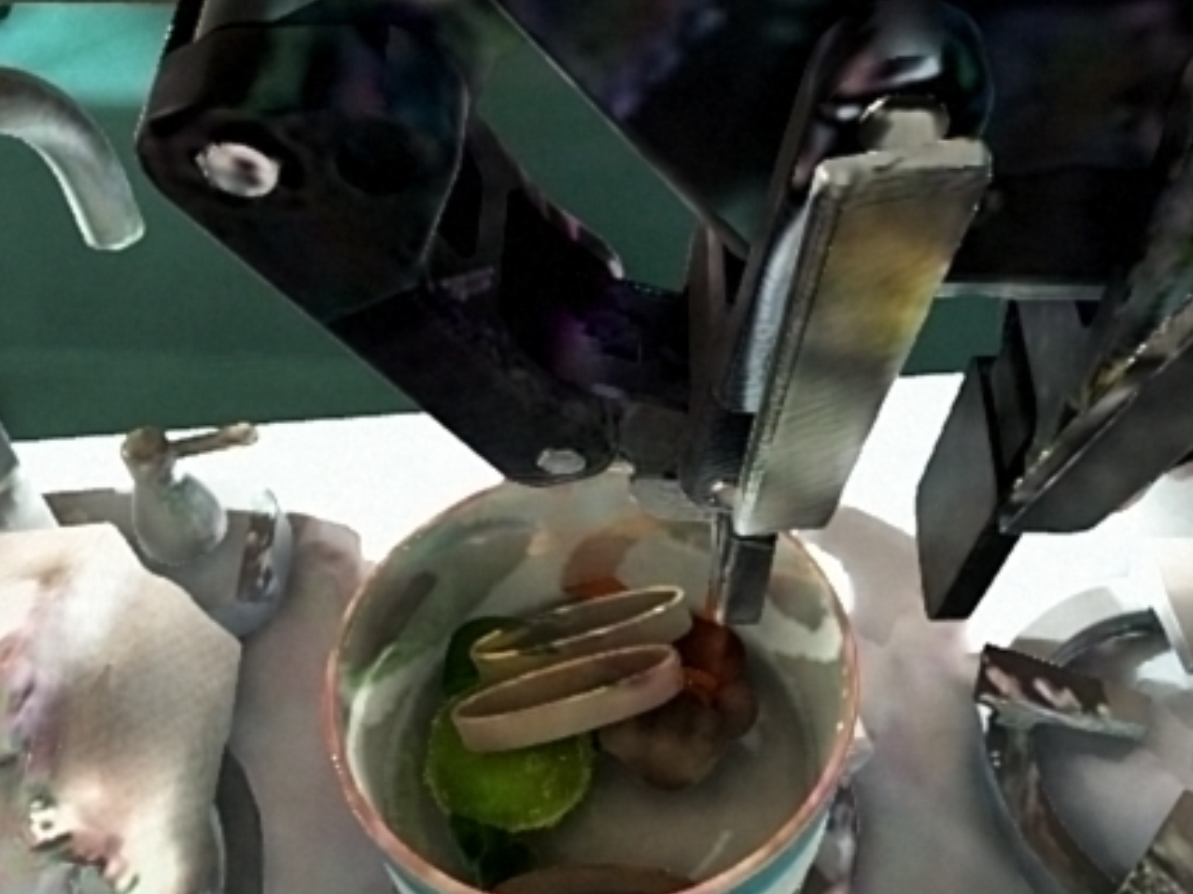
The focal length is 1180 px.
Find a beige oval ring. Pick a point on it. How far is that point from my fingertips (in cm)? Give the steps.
Where the fingertips would meet: at (838, 563), depth ≈ 17.3 cm
Beige oval ring: at (583, 679), depth ≈ 29.7 cm
Forward = object depth - fingertip depth = 29.7 - 17.3 = 12.4 cm
Right of the fingertips ≈ -4.3 cm
Down from the fingertips ≈ 4.1 cm
Total distance = √(forward² + right² + down²) = √(12.4² + (-4.3)² + 4.1²) = 13.7 cm
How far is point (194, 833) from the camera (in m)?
0.33
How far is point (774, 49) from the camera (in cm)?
8.0
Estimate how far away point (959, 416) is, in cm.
15.3
